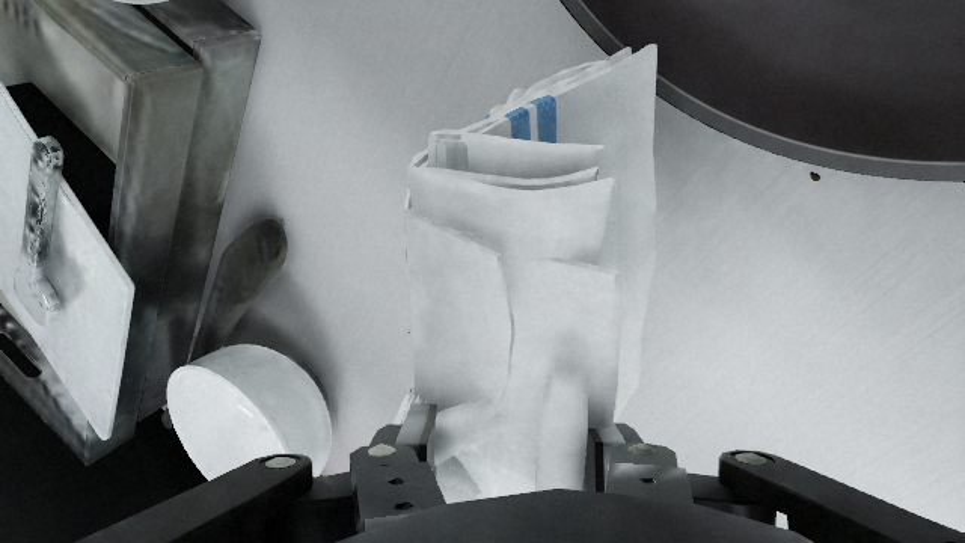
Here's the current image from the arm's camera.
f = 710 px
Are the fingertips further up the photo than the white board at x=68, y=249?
Nope.
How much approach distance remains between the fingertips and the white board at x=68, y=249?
26.3 cm ahead.
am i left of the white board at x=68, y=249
Nope.
